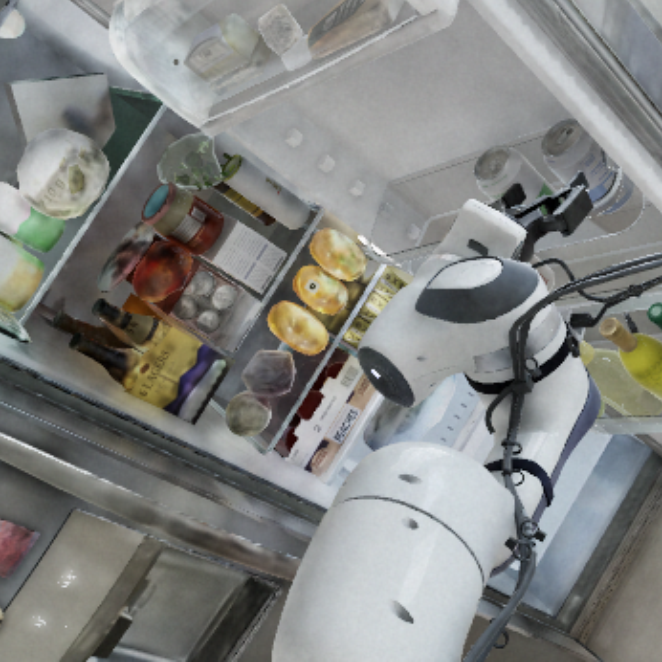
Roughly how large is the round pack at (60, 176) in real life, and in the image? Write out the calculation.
Real span ≈ 13.1 cm
Endpoints: (42, 213), (82, 133)
Span in the image = sqrt((82 - 42)^2 + (213 - 133)^2) = 89 px
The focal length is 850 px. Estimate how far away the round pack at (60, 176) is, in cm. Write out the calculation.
Depth = focal length * real span / span in the image = 850 * 13.1 / 89 = 125.1 cm
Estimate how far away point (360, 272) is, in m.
1.549
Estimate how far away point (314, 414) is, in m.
1.611
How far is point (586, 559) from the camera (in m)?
1.876
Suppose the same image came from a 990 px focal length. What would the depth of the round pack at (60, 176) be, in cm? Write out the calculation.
Depth = focal length * real span / span in the image = 990 * 13.1 / 89 = 145.7 cm
